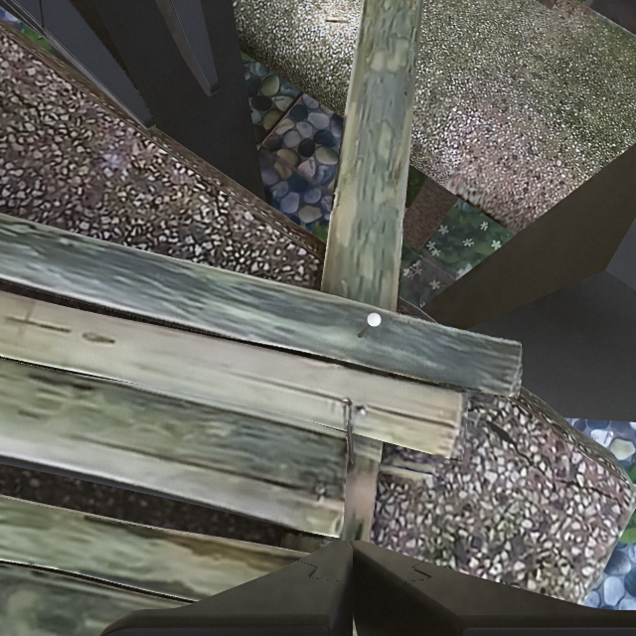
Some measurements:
Of the green bamboo slat panel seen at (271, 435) and pixel (432, 496), which is nearer to your fingertips? -> My pick is the green bamboo slat panel.
How far in front of the tool tip does pixel (75, 484) sit along the gripper's pointing direction, ignoring sideways offset? I need it in centimeters. -> 6.0cm more.
How far is pixel (75, 484) laterally from where the fingertips are? I need it in centimeters. -> Approximately 11.5cm left.
Would you need to slide right to line up with pixel (296, 270)? Write 1 for yes and 0 for no. -> 0
